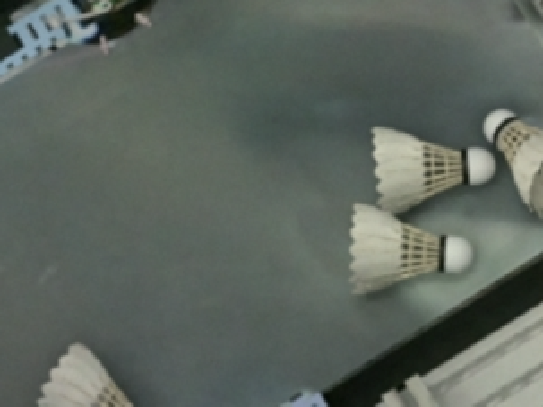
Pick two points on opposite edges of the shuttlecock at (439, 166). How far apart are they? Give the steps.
Real span ≈ 8.9 cm
Opposite edges: (374, 171), (494, 163)
Apparent span = √((494 - 374)² + (171 - 163)²) = 120 px
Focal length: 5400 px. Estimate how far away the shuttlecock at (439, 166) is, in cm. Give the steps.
Depth = focal length × real span / apparent span = 5400 × 8.9 / 120 = 400.5 cm
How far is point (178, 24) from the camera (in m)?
4.036
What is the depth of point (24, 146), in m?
4.018
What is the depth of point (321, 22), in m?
4.013
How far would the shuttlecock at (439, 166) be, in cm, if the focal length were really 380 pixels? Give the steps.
Depth = focal length × real span / apparent span = 380 × 8.9 / 120 = 28.2 cm
